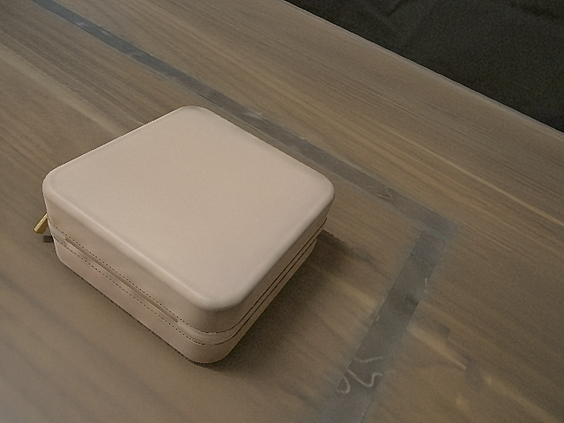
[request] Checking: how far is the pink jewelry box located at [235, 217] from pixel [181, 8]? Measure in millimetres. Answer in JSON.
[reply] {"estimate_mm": 350}
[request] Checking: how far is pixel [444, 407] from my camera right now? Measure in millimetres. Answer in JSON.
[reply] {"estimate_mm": 187}
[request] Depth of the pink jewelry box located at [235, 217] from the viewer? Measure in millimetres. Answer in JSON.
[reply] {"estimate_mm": 177}
